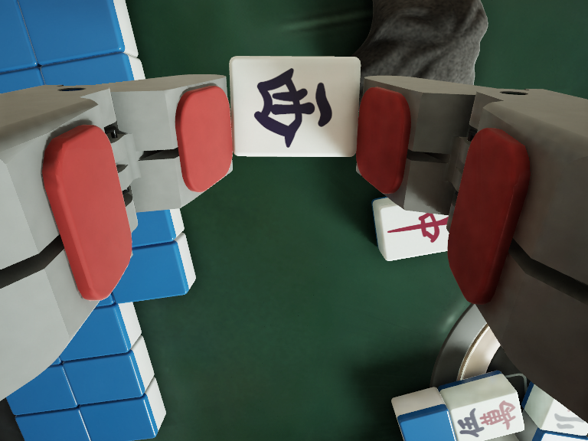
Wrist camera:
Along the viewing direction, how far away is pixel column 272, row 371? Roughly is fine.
26 centimetres.
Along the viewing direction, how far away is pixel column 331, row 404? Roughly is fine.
27 centimetres.
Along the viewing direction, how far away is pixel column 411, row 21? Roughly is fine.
17 centimetres.
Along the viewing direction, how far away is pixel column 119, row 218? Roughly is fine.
8 centimetres.
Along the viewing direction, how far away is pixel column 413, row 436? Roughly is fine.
25 centimetres.
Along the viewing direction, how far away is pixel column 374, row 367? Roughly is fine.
26 centimetres.
